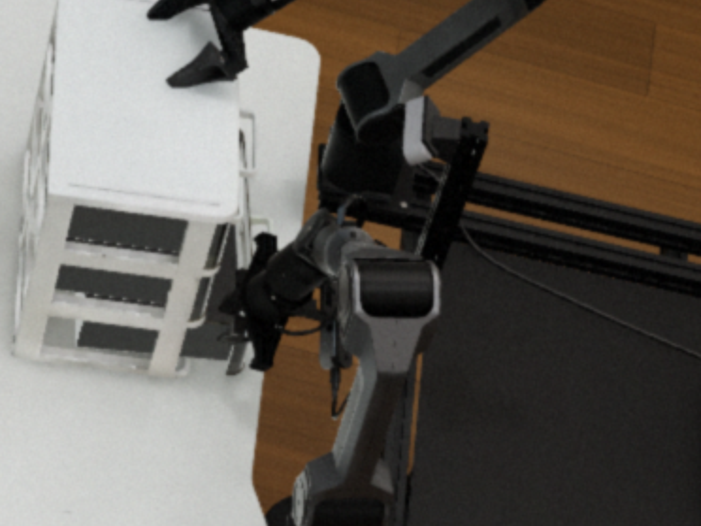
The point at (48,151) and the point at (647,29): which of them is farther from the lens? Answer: The point at (647,29).
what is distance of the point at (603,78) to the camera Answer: 16.4 ft.
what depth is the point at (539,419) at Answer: 11.2 ft.
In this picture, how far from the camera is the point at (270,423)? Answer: 14.2 ft.
